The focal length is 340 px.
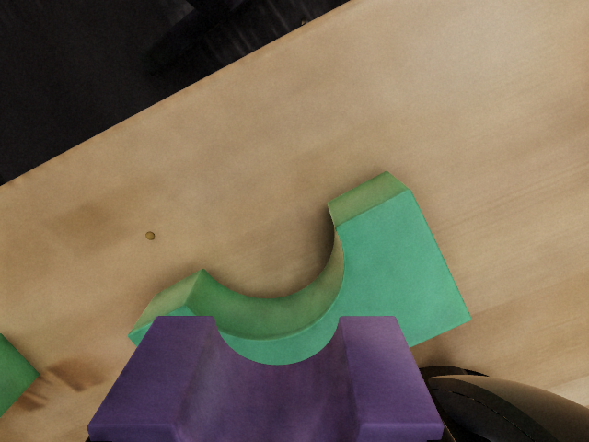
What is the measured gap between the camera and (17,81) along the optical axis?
106.3 centimetres

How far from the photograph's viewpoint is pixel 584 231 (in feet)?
0.611

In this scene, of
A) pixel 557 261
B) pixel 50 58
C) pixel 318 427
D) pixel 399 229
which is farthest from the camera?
pixel 50 58

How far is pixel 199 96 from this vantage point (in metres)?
0.162

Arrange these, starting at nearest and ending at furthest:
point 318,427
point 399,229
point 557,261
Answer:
point 318,427, point 399,229, point 557,261

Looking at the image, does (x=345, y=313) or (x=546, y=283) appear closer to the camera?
(x=345, y=313)

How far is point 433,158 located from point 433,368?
131 mm

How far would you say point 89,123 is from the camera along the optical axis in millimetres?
1110

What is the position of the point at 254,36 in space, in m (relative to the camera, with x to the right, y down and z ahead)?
(-0.121, -0.556, 1.017)

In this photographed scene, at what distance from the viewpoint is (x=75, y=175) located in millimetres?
176

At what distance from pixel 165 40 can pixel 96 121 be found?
14.37 inches

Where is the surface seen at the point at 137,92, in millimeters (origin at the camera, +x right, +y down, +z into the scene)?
(-499, -408, 1075)

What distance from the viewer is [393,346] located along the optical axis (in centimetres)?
9.2

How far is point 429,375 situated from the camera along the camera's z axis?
20.7 centimetres

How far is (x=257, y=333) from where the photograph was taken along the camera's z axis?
0.171 metres

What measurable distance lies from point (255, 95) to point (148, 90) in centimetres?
107.3

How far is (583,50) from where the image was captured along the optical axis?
0.511 feet

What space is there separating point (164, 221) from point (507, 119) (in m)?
0.184

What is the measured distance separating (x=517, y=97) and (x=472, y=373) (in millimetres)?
165

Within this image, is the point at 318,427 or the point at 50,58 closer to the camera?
the point at 318,427

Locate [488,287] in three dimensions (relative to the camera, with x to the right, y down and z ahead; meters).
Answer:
(0.114, 0.039, 0.198)

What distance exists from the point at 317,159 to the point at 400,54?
6.1 cm
